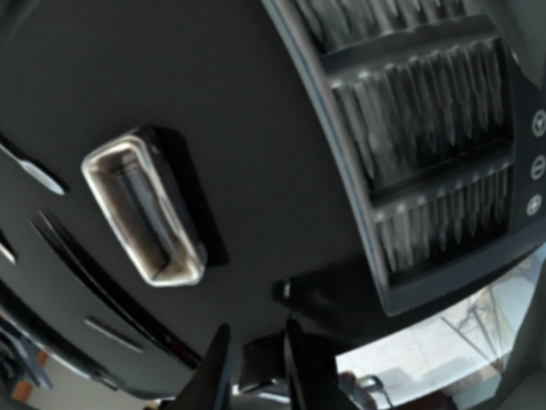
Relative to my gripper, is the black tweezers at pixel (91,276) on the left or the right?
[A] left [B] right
A
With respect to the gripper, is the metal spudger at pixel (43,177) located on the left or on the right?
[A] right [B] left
B
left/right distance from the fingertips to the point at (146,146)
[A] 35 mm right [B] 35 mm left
B
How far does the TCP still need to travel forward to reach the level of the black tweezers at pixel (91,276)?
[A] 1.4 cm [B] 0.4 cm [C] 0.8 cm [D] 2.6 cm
D
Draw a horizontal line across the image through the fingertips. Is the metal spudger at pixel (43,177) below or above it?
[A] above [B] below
A
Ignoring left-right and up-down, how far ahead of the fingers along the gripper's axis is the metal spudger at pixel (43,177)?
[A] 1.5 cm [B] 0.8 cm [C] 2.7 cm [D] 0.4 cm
C
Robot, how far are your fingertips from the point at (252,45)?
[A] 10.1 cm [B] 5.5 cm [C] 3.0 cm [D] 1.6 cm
A
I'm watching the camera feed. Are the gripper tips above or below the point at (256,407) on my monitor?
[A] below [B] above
B
